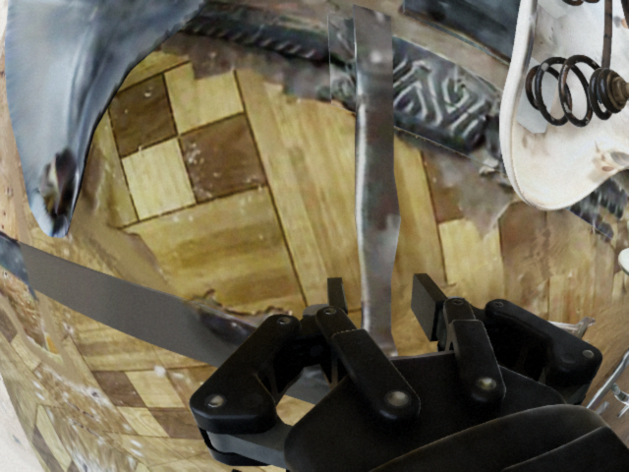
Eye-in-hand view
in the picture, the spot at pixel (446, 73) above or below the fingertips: above
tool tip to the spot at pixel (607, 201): 216 millimetres
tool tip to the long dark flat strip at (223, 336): 110 millimetres
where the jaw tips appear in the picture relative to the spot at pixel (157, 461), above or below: above
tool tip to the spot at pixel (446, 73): 136 millimetres
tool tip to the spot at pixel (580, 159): 171 millimetres
